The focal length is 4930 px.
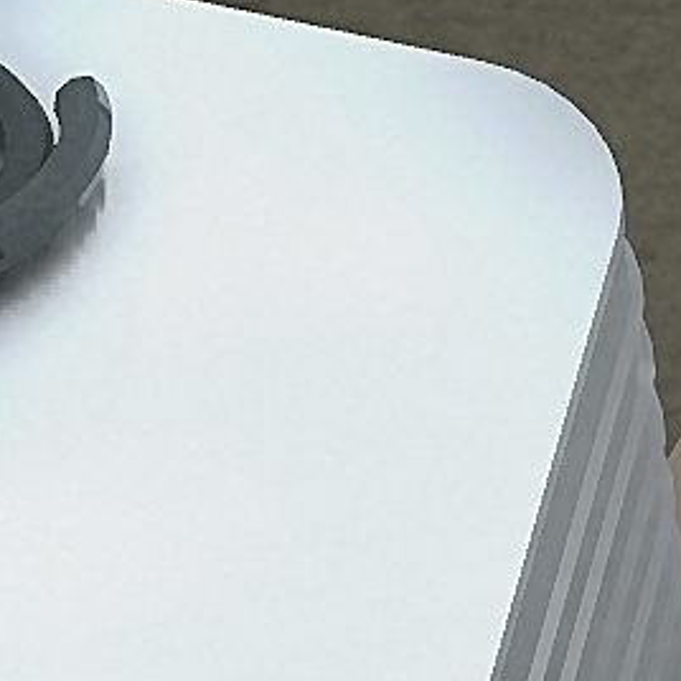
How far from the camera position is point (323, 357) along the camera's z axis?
1.029 m

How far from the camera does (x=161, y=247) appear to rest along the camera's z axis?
41.63 inches

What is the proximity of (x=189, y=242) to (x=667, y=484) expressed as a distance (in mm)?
135

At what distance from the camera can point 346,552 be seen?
0.991 meters

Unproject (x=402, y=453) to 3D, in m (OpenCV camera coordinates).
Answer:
(0.013, 0.023, 1.008)

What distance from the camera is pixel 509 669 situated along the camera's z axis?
98.6 cm

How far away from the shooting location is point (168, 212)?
3.493 feet

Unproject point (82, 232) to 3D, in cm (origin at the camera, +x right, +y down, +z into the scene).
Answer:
(-5.6, -2.3, 106.4)

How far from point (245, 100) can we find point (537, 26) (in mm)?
875

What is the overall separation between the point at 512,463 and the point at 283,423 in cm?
5.0

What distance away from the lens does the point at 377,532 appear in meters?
0.994

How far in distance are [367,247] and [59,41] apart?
0.100 metres

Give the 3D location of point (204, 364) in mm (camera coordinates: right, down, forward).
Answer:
(-28, 5, 1032)

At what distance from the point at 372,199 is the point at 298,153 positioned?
2.3cm

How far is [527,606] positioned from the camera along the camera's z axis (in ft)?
3.269

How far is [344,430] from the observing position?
101.4 cm

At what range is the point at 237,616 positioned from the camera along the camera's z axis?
98.3cm
